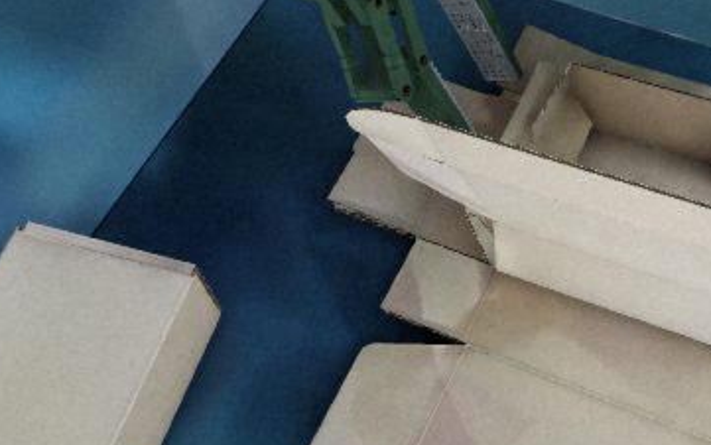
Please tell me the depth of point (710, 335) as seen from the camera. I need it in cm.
52.3 cm
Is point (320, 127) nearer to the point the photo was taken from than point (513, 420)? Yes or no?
No
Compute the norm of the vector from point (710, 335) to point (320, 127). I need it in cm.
27.9 cm
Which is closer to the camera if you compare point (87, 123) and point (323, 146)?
Point (323, 146)
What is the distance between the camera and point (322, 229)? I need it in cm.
62.3 cm
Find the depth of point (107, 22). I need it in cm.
181.3 cm
